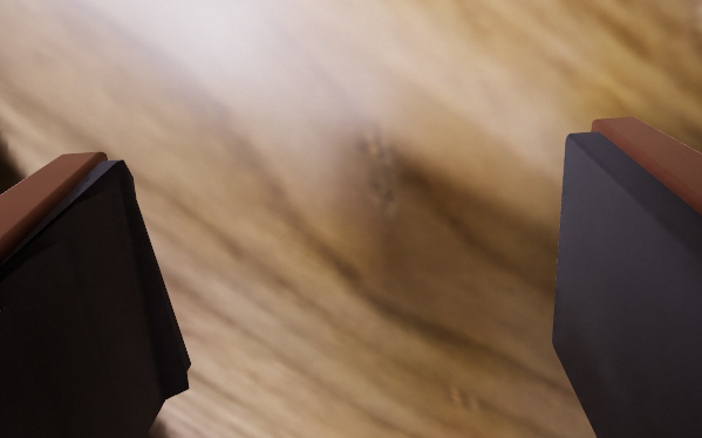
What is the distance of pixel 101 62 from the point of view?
0.101 metres

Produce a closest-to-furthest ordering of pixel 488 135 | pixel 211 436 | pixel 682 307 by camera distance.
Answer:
pixel 682 307, pixel 488 135, pixel 211 436

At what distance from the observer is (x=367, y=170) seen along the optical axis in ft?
0.333

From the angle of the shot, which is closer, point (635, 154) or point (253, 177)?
point (635, 154)

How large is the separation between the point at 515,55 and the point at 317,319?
0.055 m

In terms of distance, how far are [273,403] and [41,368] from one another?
0.257 ft

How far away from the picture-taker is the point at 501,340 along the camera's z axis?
10.9 cm

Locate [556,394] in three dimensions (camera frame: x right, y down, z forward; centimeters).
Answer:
(3.7, 3.1, 11.1)

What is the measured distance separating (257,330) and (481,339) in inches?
1.55

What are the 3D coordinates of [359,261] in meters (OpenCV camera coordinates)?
(0.001, 0.007, 0.107)

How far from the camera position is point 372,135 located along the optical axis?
0.327 ft

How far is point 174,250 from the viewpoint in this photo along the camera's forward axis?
0.360ft

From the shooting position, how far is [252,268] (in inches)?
4.30

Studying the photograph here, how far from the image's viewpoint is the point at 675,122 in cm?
9.4

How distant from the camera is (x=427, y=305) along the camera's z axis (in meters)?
0.108

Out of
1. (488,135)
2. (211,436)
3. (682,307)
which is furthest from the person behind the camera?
(211,436)

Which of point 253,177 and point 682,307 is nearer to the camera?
point 682,307

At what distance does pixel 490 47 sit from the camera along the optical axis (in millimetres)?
93

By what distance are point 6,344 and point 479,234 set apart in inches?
3.02

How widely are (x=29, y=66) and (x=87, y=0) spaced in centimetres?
1.5

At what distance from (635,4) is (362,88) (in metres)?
0.042

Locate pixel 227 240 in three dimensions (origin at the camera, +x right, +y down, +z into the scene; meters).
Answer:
(-0.021, 0.004, 0.108)

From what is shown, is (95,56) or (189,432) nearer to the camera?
(95,56)
